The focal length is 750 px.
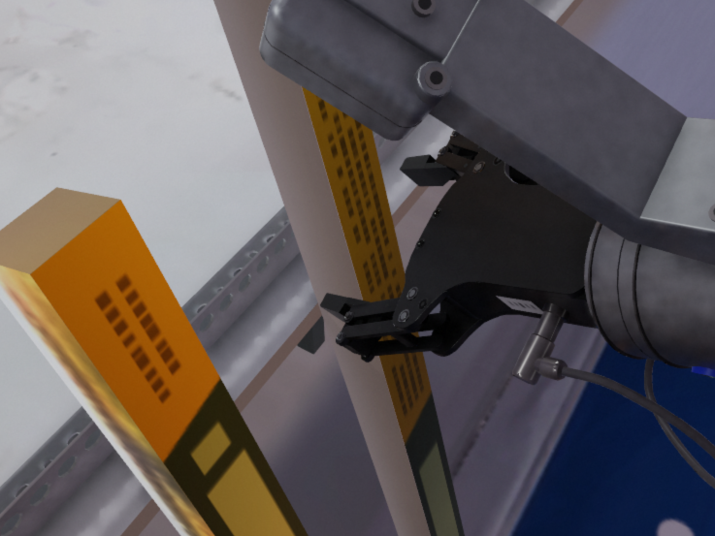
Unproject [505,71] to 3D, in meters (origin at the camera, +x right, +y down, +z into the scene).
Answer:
(0.034, -0.045, 0.172)

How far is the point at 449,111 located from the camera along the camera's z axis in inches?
6.94

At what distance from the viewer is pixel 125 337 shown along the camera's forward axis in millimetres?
330

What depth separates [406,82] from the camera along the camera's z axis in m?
0.17

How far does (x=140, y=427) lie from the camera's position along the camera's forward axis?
34.6cm

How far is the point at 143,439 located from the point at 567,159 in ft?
0.84

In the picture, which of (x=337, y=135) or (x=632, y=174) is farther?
(x=337, y=135)

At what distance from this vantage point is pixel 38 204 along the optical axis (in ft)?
1.09

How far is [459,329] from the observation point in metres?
0.30

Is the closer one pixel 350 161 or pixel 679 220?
pixel 679 220

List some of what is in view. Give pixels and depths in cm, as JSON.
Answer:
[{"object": "tube light box", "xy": [101, 319], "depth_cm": 31.8}]

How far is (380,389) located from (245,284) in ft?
0.41

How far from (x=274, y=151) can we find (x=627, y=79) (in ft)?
0.91

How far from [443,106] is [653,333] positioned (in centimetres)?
9.3

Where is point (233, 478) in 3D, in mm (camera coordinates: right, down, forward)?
(-67, 114, 405)

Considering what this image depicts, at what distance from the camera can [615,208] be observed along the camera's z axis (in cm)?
17.8

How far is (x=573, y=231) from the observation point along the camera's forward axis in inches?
9.80

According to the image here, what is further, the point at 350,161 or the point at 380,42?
the point at 350,161
